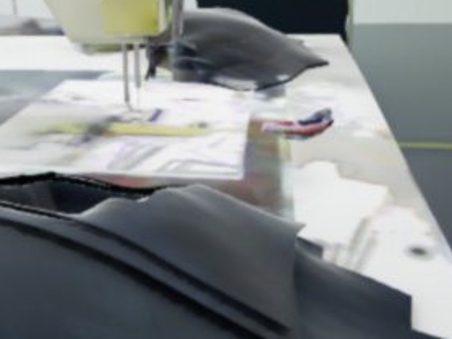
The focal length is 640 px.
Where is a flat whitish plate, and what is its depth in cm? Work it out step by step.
Position in the image: (38, 137)
Edge pixels: (6, 120), (246, 132)
Apparent size = √((246 - 6)² + (132 - 120)²) = 240 px
True size ≈ 33.3 cm
Depth = focal length × true size / apparent size = 640 × 33.3 / 240 = 88.8 cm
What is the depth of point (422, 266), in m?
0.50
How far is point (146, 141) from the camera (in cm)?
79.0
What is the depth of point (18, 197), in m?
0.45
